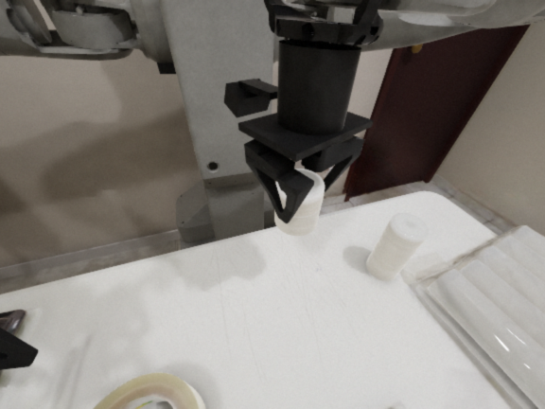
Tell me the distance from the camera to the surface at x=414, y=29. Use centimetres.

Approximately 38.0 centimeters

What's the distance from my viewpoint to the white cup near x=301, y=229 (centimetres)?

Approximately 23.9 centimeters

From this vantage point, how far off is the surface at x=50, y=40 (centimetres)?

Approximately 42.3 centimeters

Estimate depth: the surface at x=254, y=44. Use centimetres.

Approximately 40.4 centimeters

